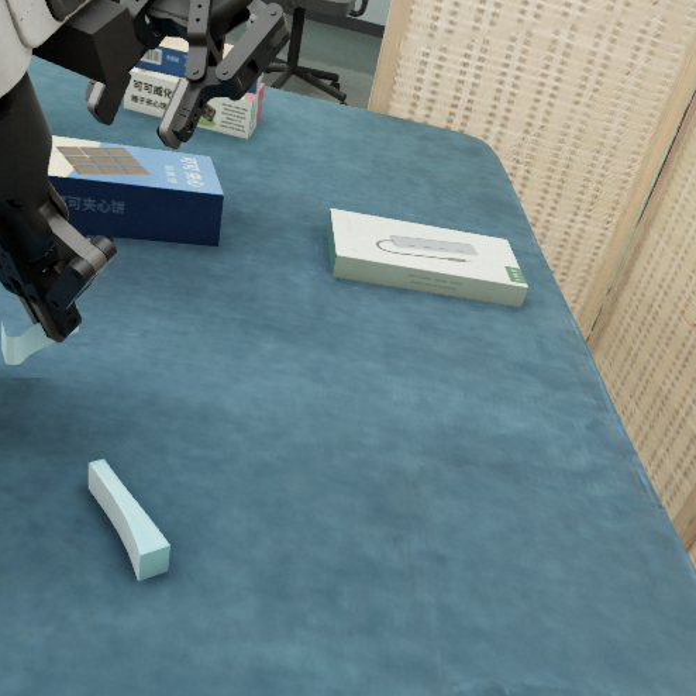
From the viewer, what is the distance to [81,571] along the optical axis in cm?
40.5

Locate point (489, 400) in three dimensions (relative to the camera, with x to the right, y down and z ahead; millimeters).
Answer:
(113, 44, 626)

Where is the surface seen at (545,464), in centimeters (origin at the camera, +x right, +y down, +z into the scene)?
(14.5, 8.6, 56.6)

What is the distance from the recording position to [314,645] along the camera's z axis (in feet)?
1.28

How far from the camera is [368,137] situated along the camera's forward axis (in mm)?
1167

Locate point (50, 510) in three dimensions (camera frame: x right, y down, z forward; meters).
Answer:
(-0.161, 0.090, 0.437)

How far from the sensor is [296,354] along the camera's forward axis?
24.73 inches

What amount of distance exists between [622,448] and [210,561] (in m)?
0.34

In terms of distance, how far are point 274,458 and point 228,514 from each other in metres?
0.06

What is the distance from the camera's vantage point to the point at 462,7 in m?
1.25

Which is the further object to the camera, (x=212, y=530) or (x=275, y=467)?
(x=275, y=467)

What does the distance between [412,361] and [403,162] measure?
51.7cm

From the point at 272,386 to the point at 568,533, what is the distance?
0.23m

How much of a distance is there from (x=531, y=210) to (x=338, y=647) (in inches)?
45.13

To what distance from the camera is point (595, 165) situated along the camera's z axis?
1.38 meters

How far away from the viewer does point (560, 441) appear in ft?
1.95

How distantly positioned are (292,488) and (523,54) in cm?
100.5

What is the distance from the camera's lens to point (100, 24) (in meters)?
0.39

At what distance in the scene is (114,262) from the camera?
0.70 meters
